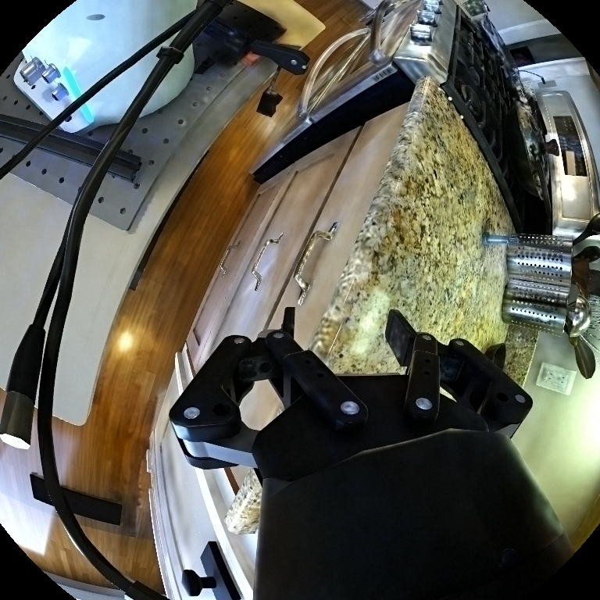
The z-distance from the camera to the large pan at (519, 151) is 36.6 cm.
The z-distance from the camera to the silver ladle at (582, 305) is 27.2 cm.
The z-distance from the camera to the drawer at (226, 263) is 86.3 cm.
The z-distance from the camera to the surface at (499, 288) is 48.8 cm.
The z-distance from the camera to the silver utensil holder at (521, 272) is 46.7 cm.
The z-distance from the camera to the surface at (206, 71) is 18.4 cm.
